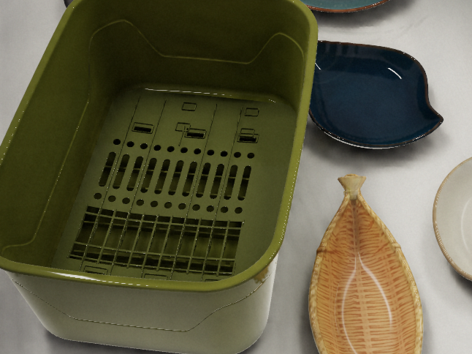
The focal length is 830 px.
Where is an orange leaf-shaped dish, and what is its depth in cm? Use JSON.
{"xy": [362, 321], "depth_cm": 82.9}
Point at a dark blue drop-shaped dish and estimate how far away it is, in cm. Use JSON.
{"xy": [375, 100], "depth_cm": 102.0}
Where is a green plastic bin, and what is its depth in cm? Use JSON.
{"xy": [163, 91], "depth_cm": 102.3}
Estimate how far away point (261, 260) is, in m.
0.687
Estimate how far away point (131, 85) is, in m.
1.024
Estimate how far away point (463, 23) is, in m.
1.116
